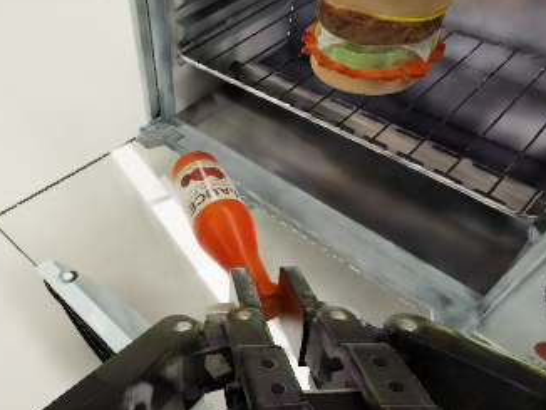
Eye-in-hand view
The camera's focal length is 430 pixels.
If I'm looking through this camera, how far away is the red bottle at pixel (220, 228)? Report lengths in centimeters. around 19.0cm
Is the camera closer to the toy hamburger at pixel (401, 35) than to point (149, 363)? nope
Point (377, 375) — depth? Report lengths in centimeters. around 9.7cm
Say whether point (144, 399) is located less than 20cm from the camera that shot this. yep
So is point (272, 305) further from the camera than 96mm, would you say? yep
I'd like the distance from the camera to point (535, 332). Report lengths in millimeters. around 222mm
